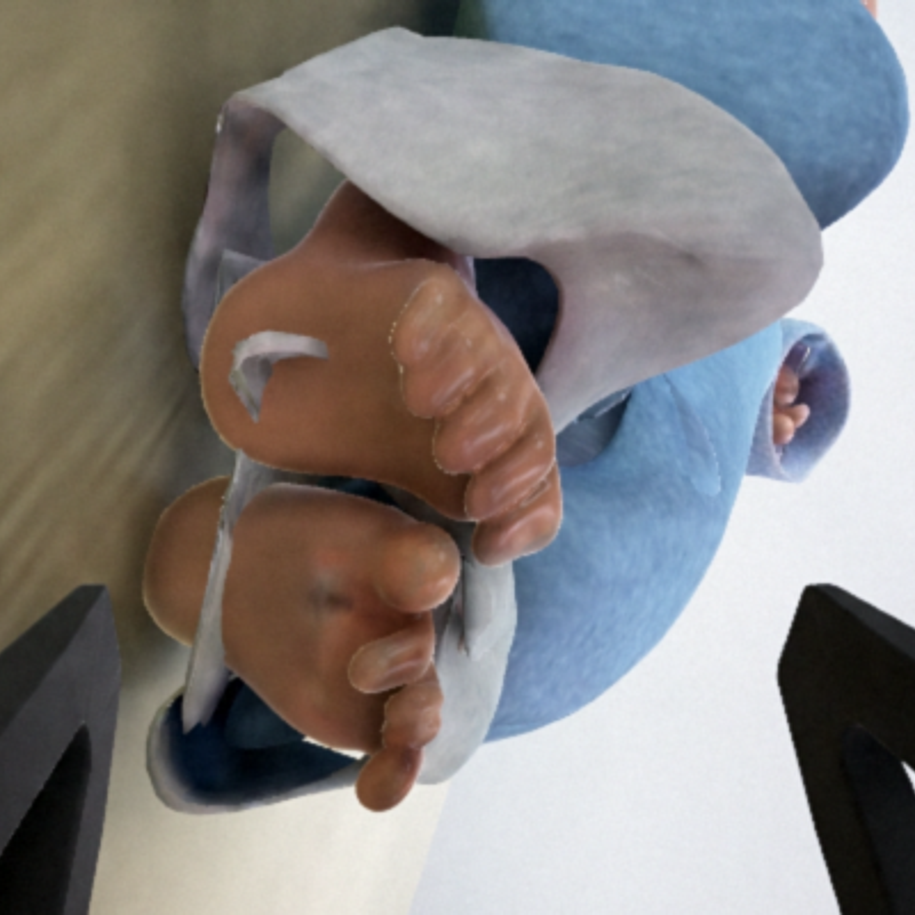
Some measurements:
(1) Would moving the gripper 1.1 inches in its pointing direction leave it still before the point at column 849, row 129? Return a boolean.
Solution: true
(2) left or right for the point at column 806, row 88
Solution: right
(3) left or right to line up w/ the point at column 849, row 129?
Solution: right
